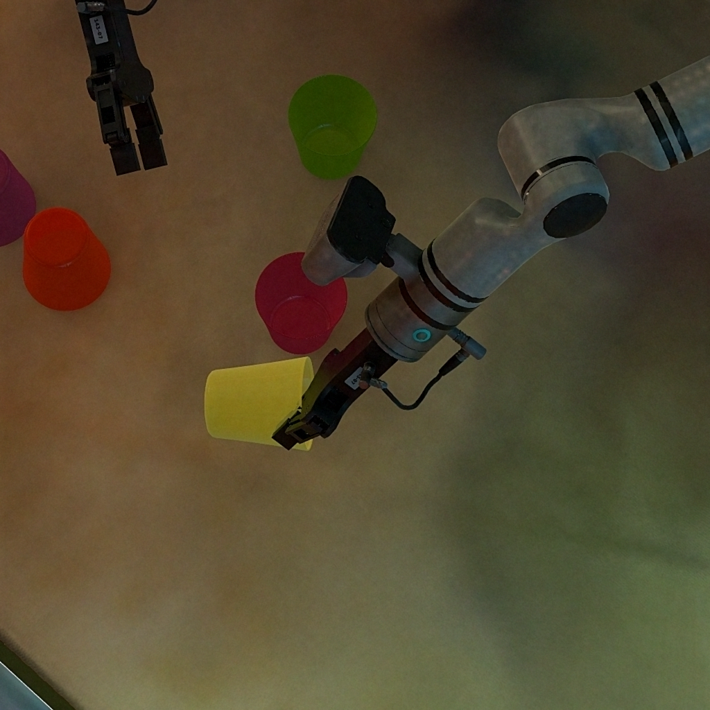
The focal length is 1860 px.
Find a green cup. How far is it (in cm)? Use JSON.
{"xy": [317, 117], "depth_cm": 164.1}
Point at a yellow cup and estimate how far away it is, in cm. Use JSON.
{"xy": [234, 391], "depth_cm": 147.4}
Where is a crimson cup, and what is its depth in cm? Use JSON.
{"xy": [299, 320], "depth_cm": 160.1}
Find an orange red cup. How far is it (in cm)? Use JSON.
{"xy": [59, 243], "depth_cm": 152.9}
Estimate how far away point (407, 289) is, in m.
1.349
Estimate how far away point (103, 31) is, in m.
1.411
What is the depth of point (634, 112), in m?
1.258
